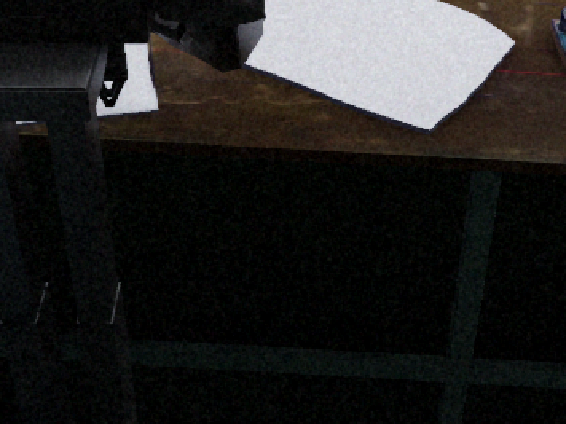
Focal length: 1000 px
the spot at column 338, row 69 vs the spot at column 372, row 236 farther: the spot at column 372, row 236
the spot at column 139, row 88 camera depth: 1.86 m
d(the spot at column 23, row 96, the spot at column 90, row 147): 0.10 m
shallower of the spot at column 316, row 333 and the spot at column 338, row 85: the spot at column 338, row 85
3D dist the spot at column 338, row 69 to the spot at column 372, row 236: 1.02 m
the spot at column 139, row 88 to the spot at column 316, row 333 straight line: 0.95 m
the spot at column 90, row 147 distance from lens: 1.11 m
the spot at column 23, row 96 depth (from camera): 1.04 m
